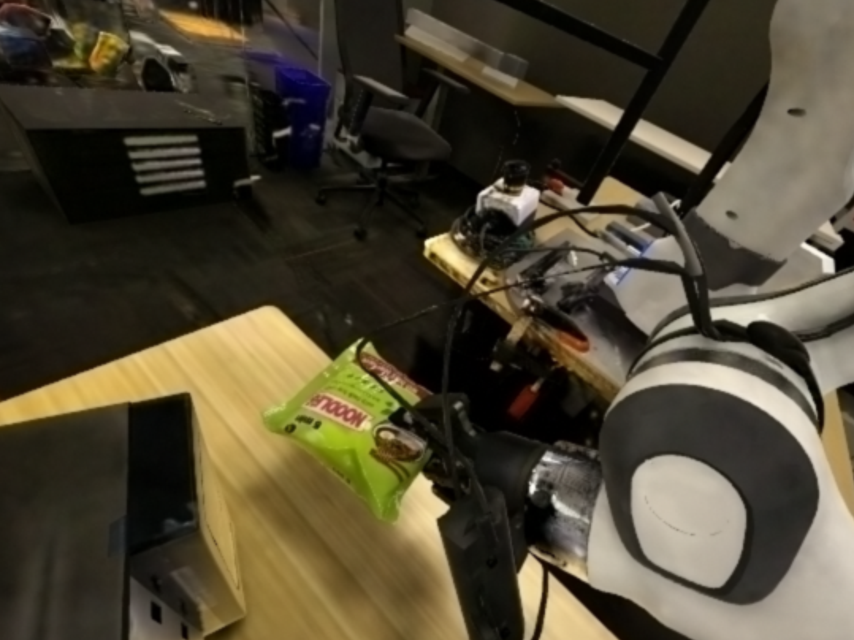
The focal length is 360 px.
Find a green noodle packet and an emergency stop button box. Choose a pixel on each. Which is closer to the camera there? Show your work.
Green noodle packet: pixel (343, 439), depth ≈ 36.4 cm
Emergency stop button box: pixel (512, 203), depth ≈ 54.3 cm
Comparison: 36.4 < 54.3
Closer to the camera: green noodle packet
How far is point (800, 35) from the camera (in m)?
0.288
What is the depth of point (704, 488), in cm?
15.7
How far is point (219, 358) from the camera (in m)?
0.517
